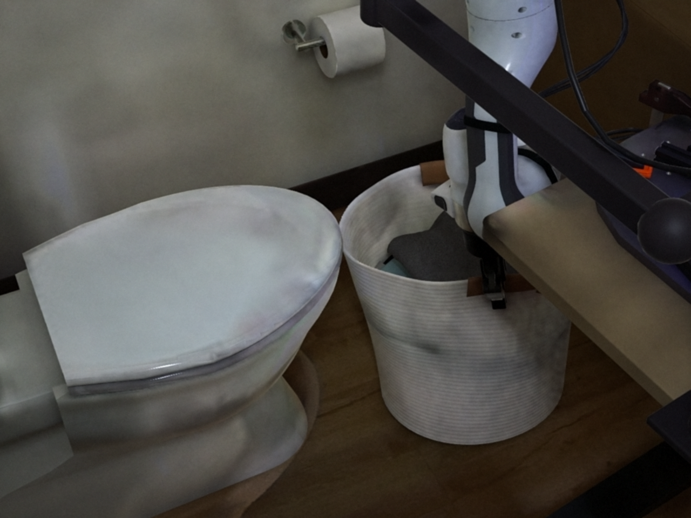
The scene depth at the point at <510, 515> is 1.80m.
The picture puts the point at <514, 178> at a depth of 1.32m.
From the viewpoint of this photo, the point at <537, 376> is 1.78m away.
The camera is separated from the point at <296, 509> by 1.82m.
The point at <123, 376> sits 1.48m from the camera.
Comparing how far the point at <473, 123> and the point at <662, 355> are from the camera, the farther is the point at <473, 123>.
